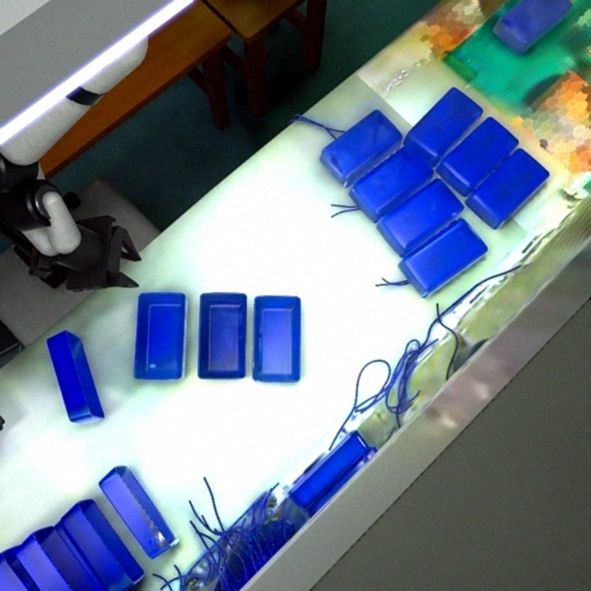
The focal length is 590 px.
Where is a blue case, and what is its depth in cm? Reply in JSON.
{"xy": [162, 332], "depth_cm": 99.2}
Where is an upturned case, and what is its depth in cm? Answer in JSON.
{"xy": [439, 200], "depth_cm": 102.9}
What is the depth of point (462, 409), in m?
0.570
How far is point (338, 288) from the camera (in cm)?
102.1
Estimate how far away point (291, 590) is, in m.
0.526
